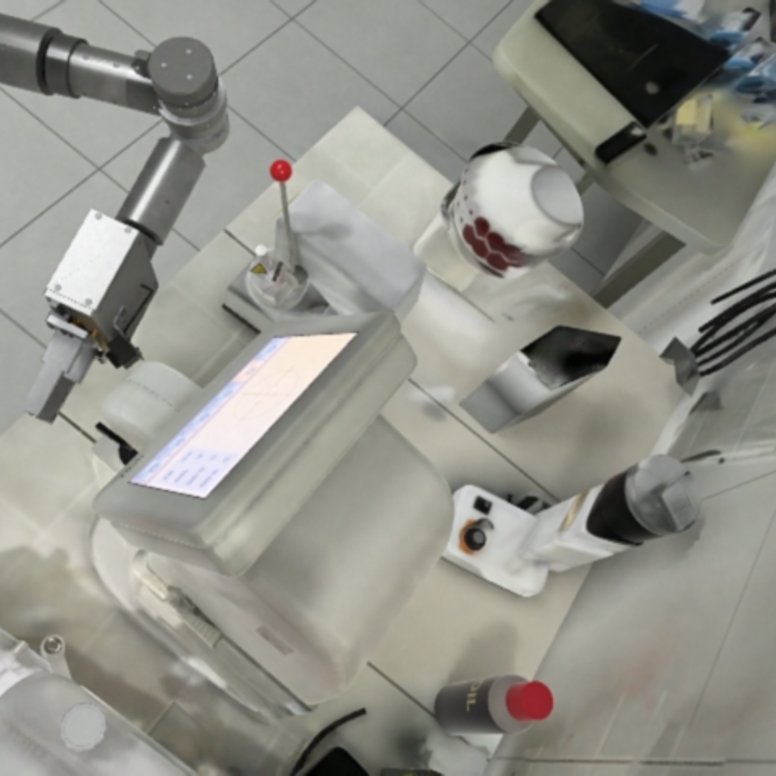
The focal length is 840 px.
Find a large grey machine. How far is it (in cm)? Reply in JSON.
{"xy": [274, 476], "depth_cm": 48.1}
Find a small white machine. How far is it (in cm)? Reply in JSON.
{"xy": [516, 556], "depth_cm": 94.9}
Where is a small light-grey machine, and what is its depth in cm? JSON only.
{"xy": [358, 253], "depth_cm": 84.5}
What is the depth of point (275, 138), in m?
2.23
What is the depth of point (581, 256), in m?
2.43
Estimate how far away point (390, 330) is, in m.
0.54
